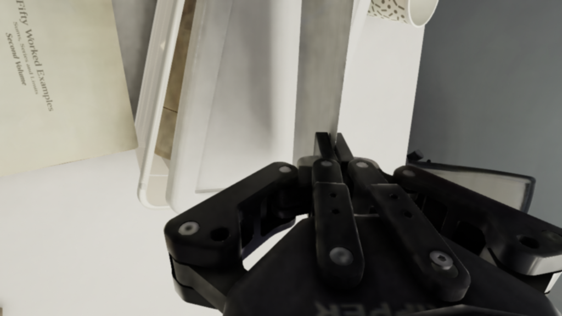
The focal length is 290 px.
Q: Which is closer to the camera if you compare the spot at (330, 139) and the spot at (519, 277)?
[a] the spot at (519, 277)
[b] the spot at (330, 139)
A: a
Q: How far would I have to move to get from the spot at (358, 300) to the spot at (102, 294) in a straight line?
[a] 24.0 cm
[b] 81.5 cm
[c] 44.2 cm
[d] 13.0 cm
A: c
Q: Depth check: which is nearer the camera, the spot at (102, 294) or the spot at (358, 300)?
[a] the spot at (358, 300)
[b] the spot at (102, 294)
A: a
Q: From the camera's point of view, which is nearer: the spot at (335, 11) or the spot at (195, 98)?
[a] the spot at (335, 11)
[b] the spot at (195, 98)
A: a
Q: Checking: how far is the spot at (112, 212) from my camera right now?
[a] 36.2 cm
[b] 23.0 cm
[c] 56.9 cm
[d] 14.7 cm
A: a
